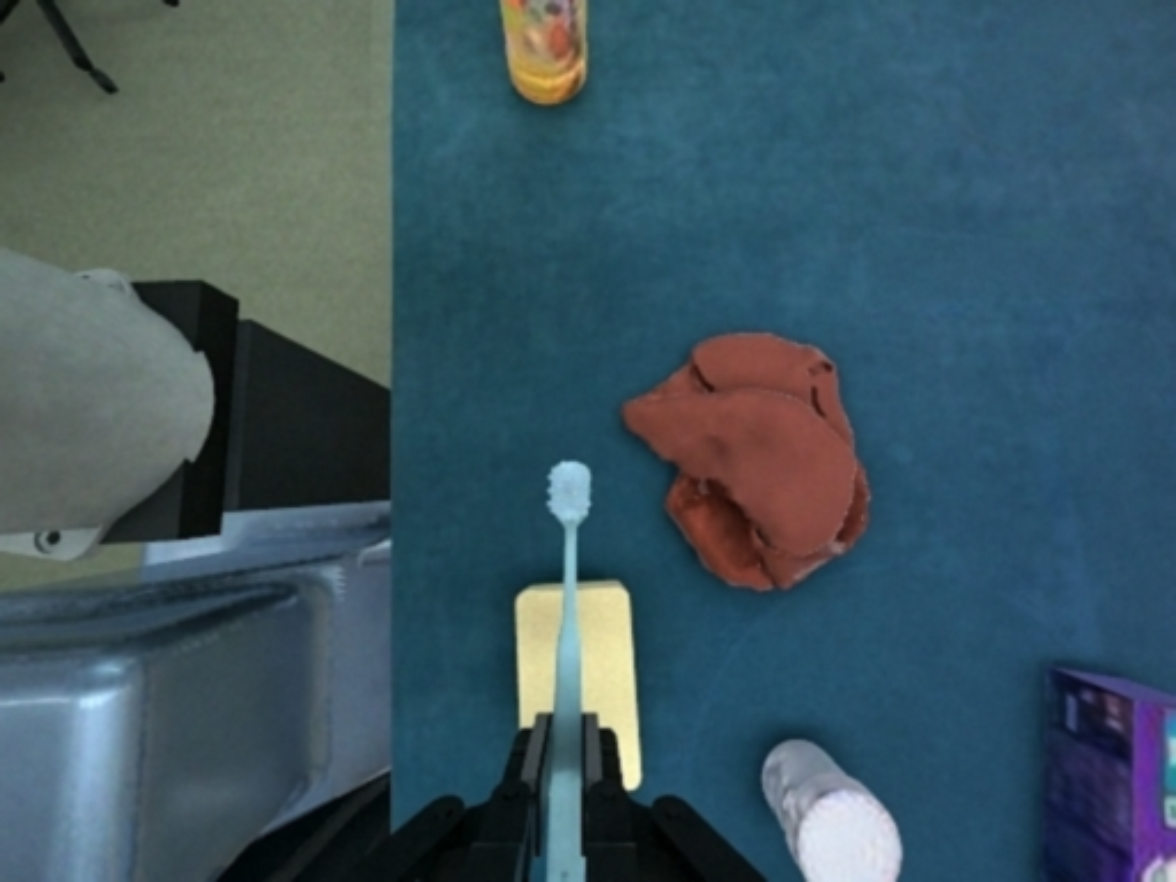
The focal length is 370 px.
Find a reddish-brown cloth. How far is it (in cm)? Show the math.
Position in the image: (766, 428)
Opposite edges: (705, 342), (812, 569)
Size in pixels = sqrt((812 - 705)**2 + (569 - 342)**2) = 251 px
Real size ~ 16.4 cm
Depth = focal length * real size / size in pixels = 370 * 16.4 / 251 = 24.2 cm
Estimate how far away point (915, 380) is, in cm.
27.1
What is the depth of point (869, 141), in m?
0.30
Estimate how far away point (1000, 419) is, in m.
0.27
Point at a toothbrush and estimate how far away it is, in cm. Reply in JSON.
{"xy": [566, 766], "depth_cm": 14.4}
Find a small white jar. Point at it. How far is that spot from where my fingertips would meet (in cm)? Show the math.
Where the fingertips would meet: at (566, 748), depth ~ 14.4 cm
Small white jar: at (793, 756), depth ~ 22.4 cm
Forward = object depth - fingertip depth = 22.4 - 14.4 = 8.0 cm
Right of the fingertips ~ 13.4 cm
Down from the fingertips ~ 7.2 cm
Distance = sqrt(forward**2 + right**2 + down**2) = sqrt(8.0**2 + 13.4**2 + 7.2**2) = 17.2 cm
